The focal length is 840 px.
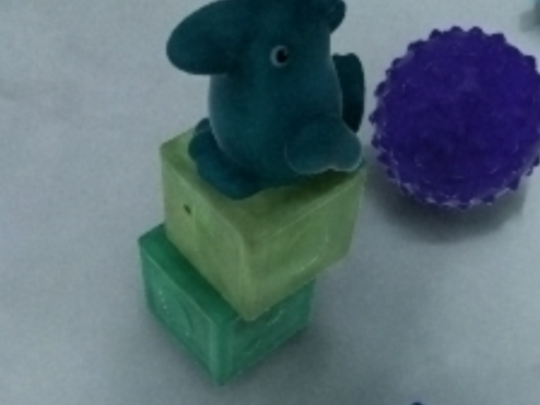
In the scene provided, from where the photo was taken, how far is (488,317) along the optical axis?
15.25 inches

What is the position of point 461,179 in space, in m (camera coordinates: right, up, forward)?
(0.087, 0.010, 0.382)

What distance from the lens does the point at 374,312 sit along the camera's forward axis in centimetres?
38.6

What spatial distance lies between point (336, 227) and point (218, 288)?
51 mm

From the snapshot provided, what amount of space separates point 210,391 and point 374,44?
25.0 centimetres

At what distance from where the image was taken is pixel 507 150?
374 mm

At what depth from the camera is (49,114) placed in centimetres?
45.9

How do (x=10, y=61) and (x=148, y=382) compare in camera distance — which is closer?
(x=148, y=382)

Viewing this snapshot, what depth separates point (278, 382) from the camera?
14.15 inches

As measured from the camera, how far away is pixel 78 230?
40.8cm

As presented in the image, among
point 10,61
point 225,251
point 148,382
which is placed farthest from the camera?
point 10,61

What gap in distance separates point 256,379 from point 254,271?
0.09 m

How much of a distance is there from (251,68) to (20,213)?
8.06 inches

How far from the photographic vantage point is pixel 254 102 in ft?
0.85

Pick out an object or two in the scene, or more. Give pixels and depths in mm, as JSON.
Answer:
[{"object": "teal toy", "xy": [283, 85], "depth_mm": 255}, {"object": "purple ball", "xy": [427, 128], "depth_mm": 375}, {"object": "light green block", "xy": [239, 242], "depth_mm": 285}]

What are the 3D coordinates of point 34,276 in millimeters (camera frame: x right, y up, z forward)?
(-110, -35, 389)

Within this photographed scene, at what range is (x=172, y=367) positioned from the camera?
1.186ft
